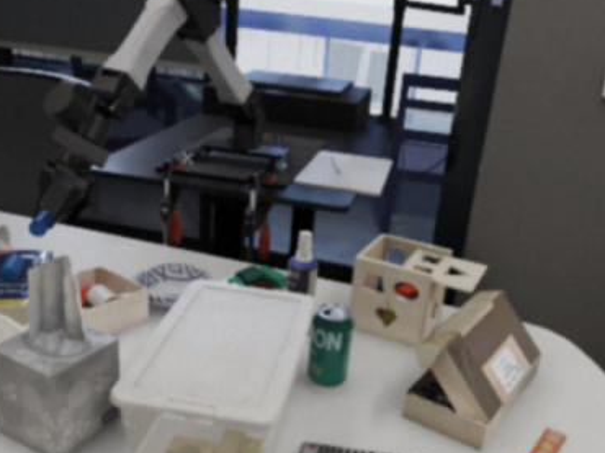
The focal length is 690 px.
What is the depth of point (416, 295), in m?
1.257
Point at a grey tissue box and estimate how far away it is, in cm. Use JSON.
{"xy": [71, 404], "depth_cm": 85.0}
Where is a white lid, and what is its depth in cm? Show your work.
Position in the image: (246, 385)
Opposite edges: (147, 341), (297, 366)
Apparent size = sqrt((297 - 147)^2 + (366 - 341)^2) = 152 px
True size: about 20.3 cm
Distance from the camera = focal length * true size / apparent size = 690 * 20.3 / 152 = 92.2 cm
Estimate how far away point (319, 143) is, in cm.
186.0
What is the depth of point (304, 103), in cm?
205.6
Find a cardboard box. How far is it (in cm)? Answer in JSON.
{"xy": [471, 383], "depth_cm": 95.4}
